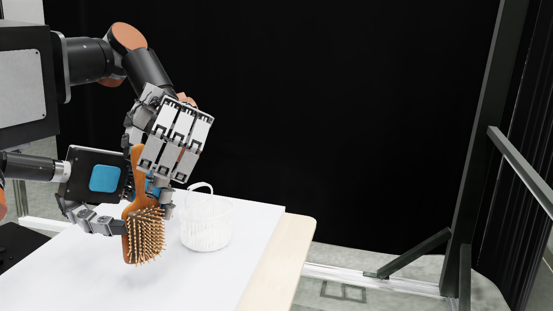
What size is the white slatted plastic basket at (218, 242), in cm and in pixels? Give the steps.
Actual size ~ 16.4 cm
Opposite edges: (201, 251), (209, 184)
Apparent size = sqrt((209 - 201)**2 + (251 - 184)**2) = 67 px
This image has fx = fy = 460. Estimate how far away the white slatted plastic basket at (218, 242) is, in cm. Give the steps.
Distance = focal length * actual size / apparent size = 460 * 16.4 / 67 = 112.6 cm
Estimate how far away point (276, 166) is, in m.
2.293
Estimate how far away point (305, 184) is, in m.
2.291
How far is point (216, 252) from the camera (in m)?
1.095
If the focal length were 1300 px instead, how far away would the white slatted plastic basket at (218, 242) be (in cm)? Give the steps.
Distance = focal length * actual size / apparent size = 1300 * 16.4 / 67 = 318.2 cm
